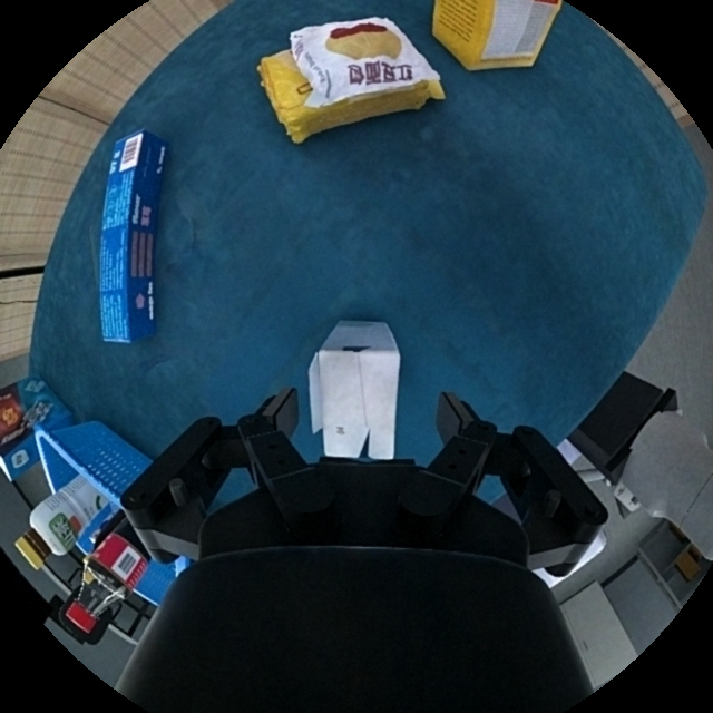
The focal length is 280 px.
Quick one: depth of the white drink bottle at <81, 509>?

0.193 m

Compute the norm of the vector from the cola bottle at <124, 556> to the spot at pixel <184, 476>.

0.292 m

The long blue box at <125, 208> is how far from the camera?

0.177 m

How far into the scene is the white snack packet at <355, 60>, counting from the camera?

0.115 m

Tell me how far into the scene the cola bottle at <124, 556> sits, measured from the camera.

0.180 m

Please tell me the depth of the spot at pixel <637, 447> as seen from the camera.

0.247 m

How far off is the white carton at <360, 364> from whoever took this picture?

0.140 m

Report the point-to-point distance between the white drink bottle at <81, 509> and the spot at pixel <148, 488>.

0.344 m

